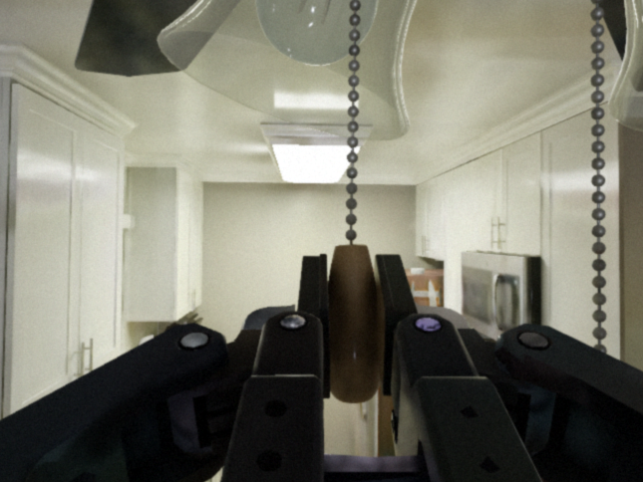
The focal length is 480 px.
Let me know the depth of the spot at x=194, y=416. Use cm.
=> About 8.9 cm
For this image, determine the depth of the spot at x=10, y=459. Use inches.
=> About 2.5 in
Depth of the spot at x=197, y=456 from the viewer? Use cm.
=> About 9.3 cm
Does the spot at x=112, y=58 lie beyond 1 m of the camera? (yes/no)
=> No
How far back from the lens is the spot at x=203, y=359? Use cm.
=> About 8.6 cm
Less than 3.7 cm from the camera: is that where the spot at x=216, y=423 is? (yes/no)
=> No
